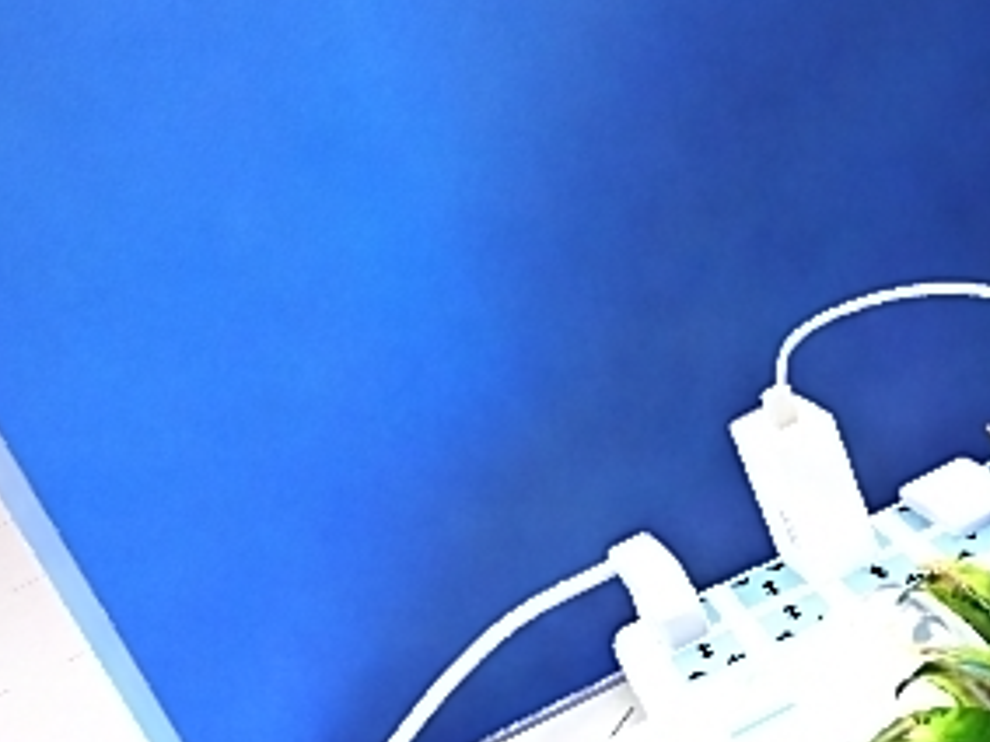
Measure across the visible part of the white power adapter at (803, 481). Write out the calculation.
Actual size ≈ 9.1 cm
Endpoints: (769, 392), (842, 580)
Size in pixels = √((842 − 769)² + (580 − 392)²) = 202 px
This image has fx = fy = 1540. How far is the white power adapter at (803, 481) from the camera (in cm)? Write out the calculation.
Depth = focal length × actual size / size in pixels = 1540 × 9.1 / 202 = 69.4 cm
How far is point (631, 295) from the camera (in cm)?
67.1
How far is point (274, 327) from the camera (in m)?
0.644
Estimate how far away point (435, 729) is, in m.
0.728
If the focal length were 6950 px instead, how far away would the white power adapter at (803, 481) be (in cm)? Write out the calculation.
Depth = focal length × actual size / size in pixels = 6950 × 9.1 / 202 = 313.1 cm
